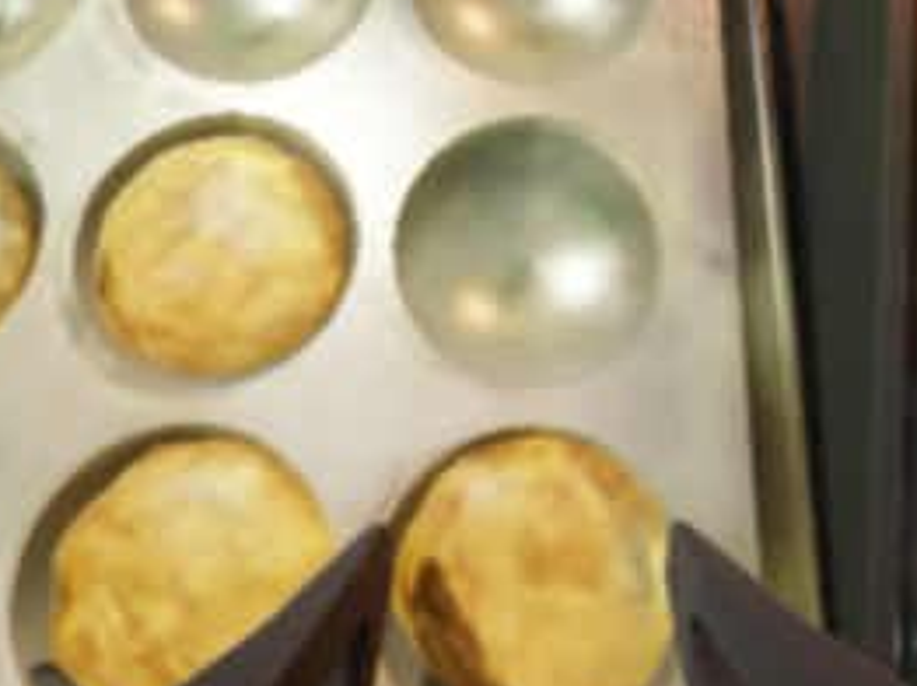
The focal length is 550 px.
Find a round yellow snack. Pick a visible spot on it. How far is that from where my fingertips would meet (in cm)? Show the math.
Where the fingertips would meet: at (528, 549), depth ≈ 10.3 cm
Round yellow snack: at (477, 579), depth ≈ 10.9 cm
Ahead = object depth - fingertip depth = 10.9 - 10.3 = 0.6 cm
Right of the fingertips ≈ -1.0 cm
Down from the fingertips ≈ 0.9 cm
Total distance = √(ahead² + right² + down²) = √(0.6² + (-1.0)² + 0.9²) = 1.5 cm
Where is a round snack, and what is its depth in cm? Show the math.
Pixel: (211, 225)
Edge pixels: (95, 257), (346, 257)
Size in pixels = 346 - 95 = 251 px
Actual size ≈ 5.6 cm
Distance from the camera = focal length · actual size / size in pixels = 550 · 5.6 / 251 = 12.3 cm
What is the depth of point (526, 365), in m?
0.128
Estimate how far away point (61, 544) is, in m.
0.115
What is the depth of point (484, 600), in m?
0.108
